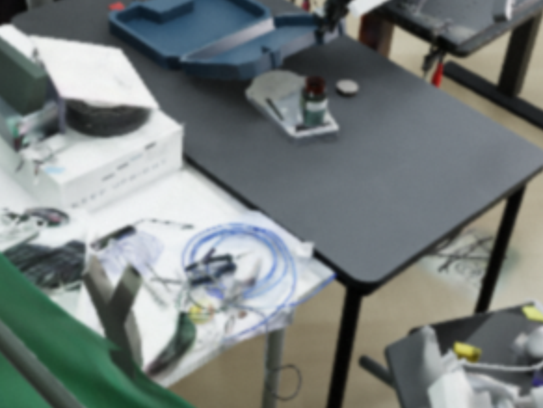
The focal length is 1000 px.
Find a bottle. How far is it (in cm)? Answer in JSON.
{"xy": [317, 110], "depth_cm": 234.3}
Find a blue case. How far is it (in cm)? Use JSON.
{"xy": [194, 23], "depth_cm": 270.3}
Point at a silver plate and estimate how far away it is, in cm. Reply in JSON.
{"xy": [268, 86], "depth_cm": 248.9}
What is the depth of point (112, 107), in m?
2.160
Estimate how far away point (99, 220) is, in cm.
213.5
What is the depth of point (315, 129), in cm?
237.5
